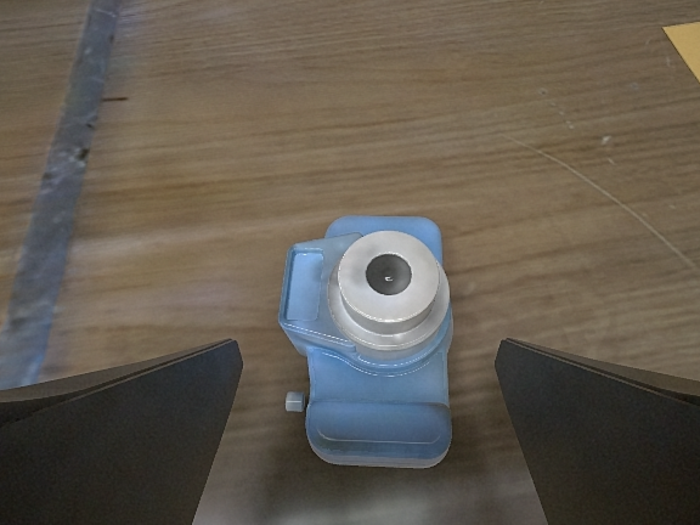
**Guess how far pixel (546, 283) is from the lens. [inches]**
6.4 inches.

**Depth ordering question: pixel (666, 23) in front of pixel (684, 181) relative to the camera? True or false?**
False.

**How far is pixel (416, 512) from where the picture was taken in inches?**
5.2 inches.

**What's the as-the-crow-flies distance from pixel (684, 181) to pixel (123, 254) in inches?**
9.5 inches.

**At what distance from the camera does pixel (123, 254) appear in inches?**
7.0 inches.

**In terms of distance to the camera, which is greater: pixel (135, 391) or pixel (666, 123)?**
Pixel (666, 123).

